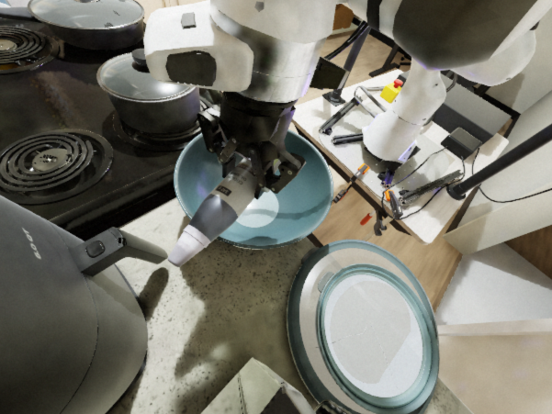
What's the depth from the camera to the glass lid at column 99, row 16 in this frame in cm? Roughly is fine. approx. 56 centimeters
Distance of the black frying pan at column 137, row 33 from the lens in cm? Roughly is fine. approx. 63 centimeters
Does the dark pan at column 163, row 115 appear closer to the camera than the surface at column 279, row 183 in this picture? no
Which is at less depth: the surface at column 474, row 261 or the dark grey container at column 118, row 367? the dark grey container at column 118, row 367
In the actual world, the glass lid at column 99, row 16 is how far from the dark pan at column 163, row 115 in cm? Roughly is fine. approx. 40 centimeters
